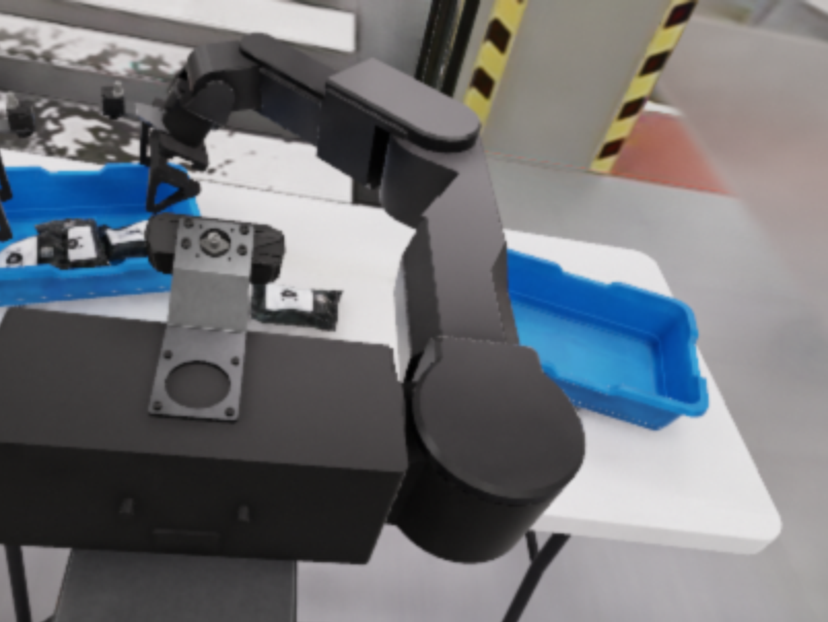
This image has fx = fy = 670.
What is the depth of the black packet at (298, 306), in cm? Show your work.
Actual size ≈ 12.0 cm
Endpoints: (251, 301), (337, 311)
Apparent size = √((337 - 251)² + (311 - 301)²) = 87 px
Depth = focal length × actual size / apparent size = 670 × 12.0 / 87 = 92.4 cm
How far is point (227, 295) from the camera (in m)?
0.450
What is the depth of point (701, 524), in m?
0.812
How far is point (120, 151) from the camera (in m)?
2.516
